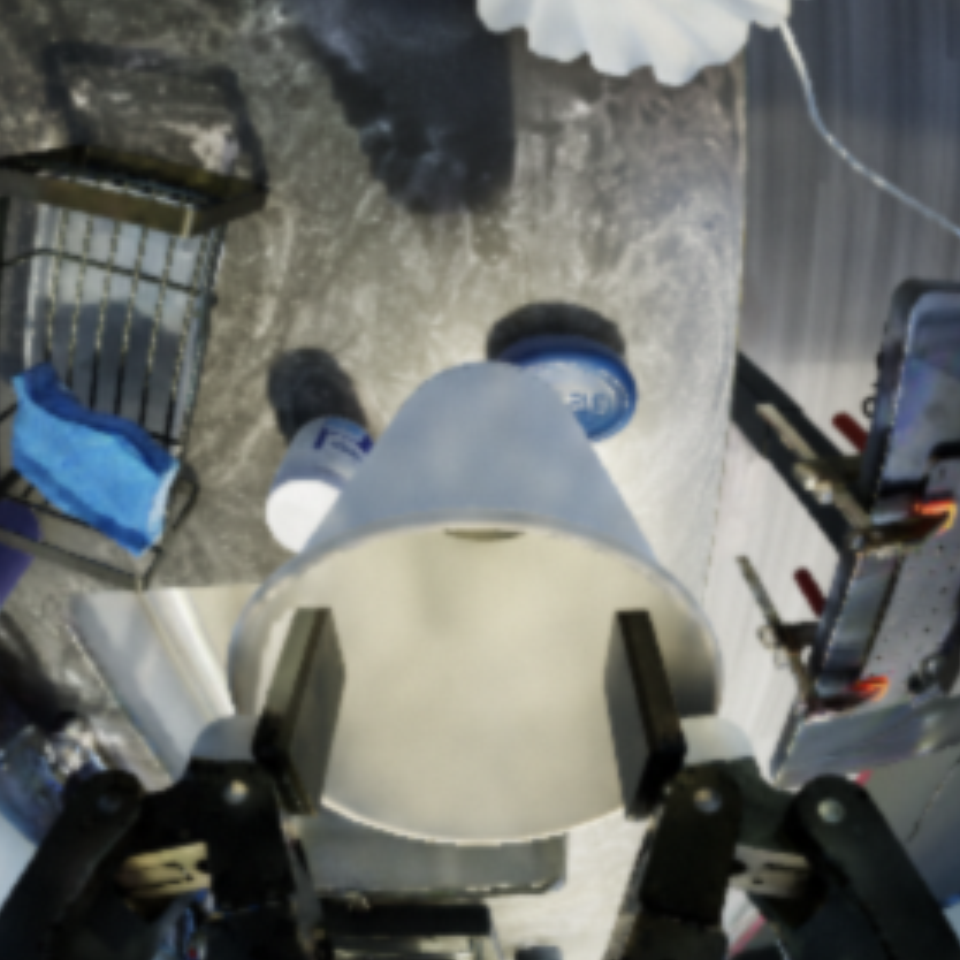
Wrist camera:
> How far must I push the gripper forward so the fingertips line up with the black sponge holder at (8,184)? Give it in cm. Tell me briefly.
Approx. 11.1 cm.
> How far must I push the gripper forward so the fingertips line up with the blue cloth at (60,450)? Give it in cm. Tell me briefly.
Approx. 14.2 cm.
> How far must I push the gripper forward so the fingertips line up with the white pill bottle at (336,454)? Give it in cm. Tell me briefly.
Approx. 16.7 cm.
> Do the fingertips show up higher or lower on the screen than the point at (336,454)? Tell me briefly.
In the image, the fingertips appear lower than the point at (336,454).
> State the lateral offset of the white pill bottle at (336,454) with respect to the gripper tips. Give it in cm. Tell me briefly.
My estimate is 7.0 cm to the left.
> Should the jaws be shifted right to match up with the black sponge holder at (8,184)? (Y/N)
N.
